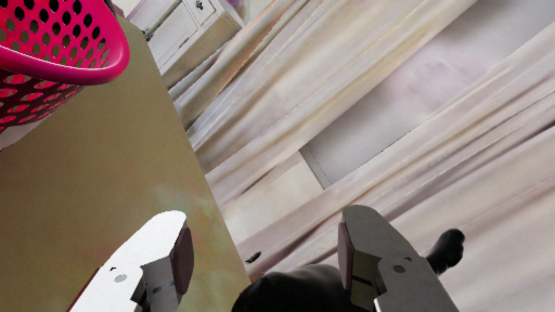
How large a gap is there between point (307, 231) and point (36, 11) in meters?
1.271

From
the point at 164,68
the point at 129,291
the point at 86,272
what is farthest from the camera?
the point at 164,68

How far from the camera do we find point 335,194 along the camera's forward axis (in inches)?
57.12

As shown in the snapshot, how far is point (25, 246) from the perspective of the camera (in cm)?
37.5

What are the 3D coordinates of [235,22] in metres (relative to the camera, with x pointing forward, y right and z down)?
(1.686, -0.235, -0.755)

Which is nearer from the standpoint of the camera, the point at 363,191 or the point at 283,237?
the point at 363,191

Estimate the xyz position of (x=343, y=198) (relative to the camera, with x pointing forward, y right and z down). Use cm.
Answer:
(145.1, 31.8, 20.8)

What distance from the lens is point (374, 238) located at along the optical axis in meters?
0.151

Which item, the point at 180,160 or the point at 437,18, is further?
the point at 437,18

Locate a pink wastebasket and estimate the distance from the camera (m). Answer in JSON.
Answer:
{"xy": [61, 76], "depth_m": 0.249}

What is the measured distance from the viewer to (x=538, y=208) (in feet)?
3.573

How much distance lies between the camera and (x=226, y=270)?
648mm

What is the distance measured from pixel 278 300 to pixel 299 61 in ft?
5.243

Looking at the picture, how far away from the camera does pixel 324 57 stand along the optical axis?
1693 mm

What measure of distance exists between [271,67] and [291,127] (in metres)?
0.400

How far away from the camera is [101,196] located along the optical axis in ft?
1.678

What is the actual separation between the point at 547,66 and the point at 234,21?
4.698ft

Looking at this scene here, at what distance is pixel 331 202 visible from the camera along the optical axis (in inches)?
57.62
